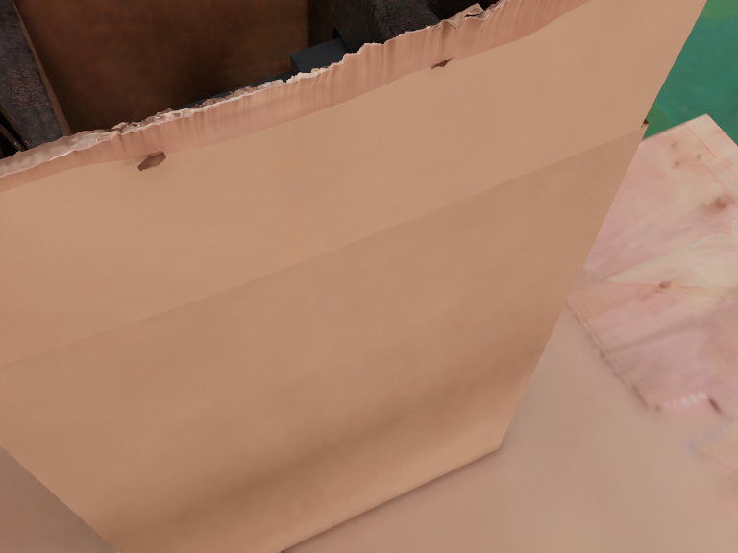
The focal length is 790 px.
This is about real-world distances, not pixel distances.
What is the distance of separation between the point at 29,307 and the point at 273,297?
127 millimetres

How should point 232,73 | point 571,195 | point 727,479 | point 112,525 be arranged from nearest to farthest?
point 571,195, point 112,525, point 232,73, point 727,479

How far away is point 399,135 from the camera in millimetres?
347

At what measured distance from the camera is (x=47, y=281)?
318 mm

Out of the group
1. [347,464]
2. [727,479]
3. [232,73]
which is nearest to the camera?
[232,73]

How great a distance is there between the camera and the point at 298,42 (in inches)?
26.36

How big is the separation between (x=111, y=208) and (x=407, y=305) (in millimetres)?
244

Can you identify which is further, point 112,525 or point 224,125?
point 112,525

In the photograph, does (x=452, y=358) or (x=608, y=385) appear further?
(x=608, y=385)

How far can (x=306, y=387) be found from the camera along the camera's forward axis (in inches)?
21.11

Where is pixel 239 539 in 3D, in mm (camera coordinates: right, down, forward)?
(-125, 255, 763)

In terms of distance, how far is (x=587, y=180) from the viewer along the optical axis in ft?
1.573

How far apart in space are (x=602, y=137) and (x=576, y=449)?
584 mm

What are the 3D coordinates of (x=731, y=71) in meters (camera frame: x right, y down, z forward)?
(0.700, -0.396, 1.521)

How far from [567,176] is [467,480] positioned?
544 mm

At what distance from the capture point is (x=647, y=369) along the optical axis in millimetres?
998

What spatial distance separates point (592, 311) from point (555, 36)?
751mm

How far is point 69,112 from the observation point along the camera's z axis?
24.41 inches

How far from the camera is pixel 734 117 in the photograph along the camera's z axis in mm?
1458

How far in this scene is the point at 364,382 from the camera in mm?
578

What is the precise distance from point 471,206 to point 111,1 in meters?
0.313

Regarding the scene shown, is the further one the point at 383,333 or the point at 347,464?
the point at 347,464

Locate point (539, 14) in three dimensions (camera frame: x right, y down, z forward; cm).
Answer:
(6.9, -10.6, 32.0)
